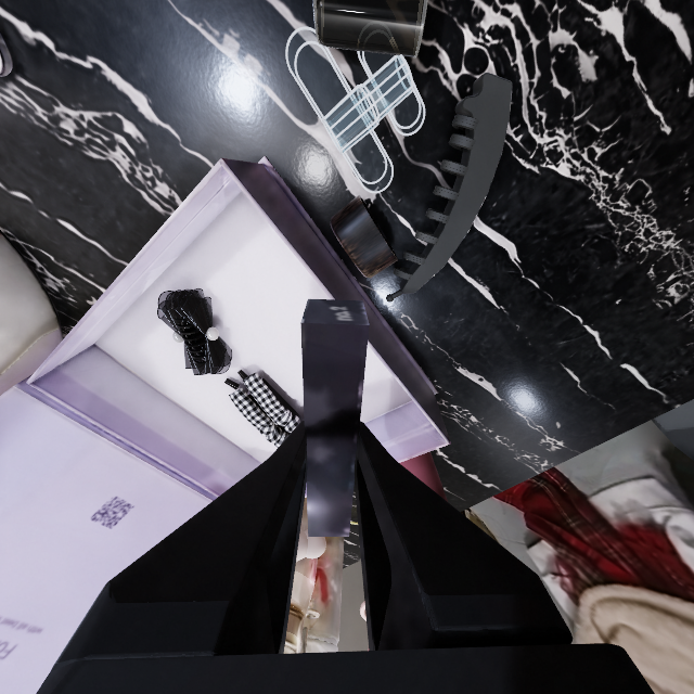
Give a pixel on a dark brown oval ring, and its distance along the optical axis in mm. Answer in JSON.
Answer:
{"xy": [363, 240], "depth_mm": 153}

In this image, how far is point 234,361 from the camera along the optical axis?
24.6 centimetres

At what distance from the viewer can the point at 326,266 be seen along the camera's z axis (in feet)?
0.549

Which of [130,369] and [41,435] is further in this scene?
[130,369]

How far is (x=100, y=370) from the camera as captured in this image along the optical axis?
0.774ft

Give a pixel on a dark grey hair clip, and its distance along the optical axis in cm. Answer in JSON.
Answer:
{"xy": [478, 143], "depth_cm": 14.4}

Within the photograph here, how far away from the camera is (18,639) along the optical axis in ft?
0.625

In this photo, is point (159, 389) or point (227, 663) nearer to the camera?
point (227, 663)

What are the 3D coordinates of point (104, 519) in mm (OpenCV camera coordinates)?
(-194, 139, 218)

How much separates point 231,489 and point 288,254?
164mm

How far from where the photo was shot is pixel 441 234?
169 millimetres

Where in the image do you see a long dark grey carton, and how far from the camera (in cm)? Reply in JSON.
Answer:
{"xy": [322, 354], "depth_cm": 8.4}

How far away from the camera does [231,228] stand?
18.4 centimetres

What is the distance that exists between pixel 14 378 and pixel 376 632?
1.001 ft

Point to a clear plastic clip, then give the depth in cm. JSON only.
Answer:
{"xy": [367, 155], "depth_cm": 15.8}

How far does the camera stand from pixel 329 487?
0.377 feet

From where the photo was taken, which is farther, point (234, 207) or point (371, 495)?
point (234, 207)

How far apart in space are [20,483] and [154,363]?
0.373 ft

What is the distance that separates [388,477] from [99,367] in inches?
11.13

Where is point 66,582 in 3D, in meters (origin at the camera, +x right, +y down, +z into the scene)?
(-0.211, 0.178, 0.205)

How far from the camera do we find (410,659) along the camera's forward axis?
32 millimetres
